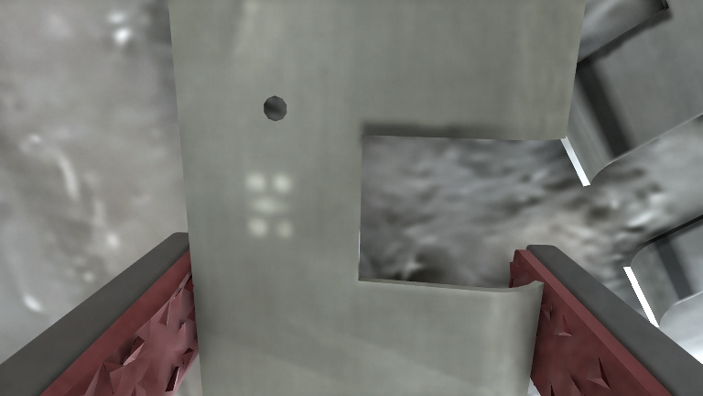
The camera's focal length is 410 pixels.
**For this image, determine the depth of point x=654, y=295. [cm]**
9.1

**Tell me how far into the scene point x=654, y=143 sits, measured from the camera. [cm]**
8.5

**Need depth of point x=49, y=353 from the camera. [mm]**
41

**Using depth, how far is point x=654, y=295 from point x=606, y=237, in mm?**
16

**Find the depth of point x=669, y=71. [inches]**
3.0

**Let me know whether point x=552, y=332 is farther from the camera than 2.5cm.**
Yes.

